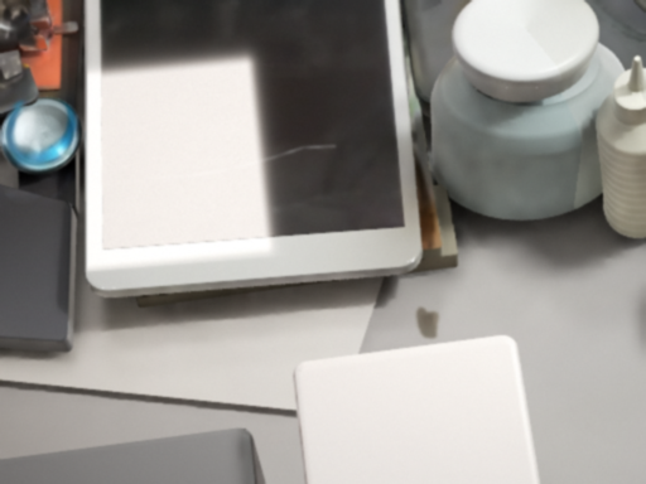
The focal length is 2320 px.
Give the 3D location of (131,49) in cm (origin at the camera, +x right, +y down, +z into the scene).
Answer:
(-8.3, -8.3, 100.1)

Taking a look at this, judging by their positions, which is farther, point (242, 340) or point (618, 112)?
point (242, 340)

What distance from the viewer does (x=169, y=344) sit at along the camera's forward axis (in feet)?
3.15

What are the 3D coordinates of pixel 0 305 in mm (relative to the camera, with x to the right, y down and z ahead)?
(-134, 26, 960)

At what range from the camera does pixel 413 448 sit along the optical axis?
0.76 metres

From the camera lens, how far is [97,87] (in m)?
0.99

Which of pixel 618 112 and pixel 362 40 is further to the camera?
pixel 362 40

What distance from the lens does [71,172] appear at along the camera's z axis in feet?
3.25

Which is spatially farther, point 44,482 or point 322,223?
point 322,223

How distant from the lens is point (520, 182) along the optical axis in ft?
3.06

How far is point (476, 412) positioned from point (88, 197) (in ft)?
0.85

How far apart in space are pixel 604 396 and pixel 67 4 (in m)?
0.30

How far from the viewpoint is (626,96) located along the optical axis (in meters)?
0.87

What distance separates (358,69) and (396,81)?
1.7 cm

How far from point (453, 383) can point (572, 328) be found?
19.3 cm

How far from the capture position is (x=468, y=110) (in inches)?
35.60

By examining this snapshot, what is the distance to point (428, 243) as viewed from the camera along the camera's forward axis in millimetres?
953
